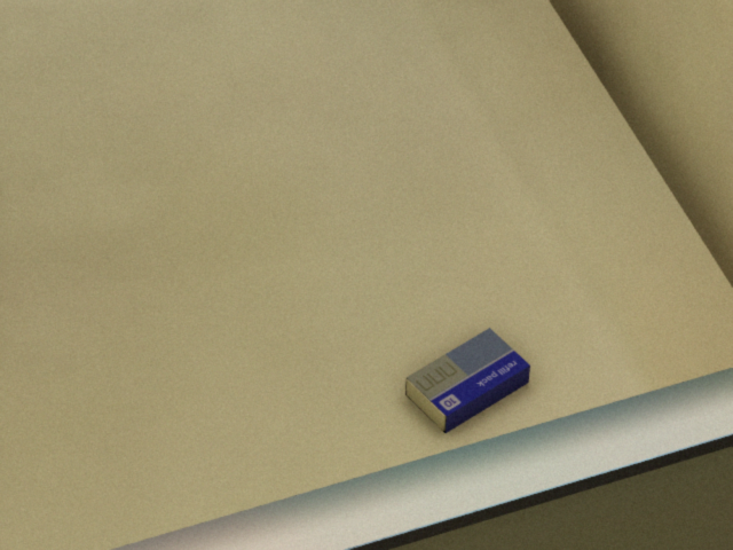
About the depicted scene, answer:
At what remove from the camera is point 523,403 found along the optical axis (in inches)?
56.51

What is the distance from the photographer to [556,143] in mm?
1561

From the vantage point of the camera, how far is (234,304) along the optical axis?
1.477 meters

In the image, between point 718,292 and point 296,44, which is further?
point 296,44

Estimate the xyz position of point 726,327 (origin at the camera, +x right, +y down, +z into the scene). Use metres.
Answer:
(0.186, 0.027, 1.473)

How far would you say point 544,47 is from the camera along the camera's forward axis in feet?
5.293

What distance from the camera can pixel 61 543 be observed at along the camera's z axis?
1.370m

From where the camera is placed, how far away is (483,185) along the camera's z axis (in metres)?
1.539

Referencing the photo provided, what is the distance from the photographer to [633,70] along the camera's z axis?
154.7 centimetres

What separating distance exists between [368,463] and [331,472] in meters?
0.019

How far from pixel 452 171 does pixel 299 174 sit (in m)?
0.083

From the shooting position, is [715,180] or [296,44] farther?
[296,44]

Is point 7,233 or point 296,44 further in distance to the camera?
point 296,44

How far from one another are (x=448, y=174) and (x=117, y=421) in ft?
0.798

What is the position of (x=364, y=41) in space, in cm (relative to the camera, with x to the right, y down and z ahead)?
(-0.1, -13.2, 161.3)

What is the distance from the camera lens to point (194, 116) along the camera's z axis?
1570 millimetres

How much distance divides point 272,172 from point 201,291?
9.4 centimetres
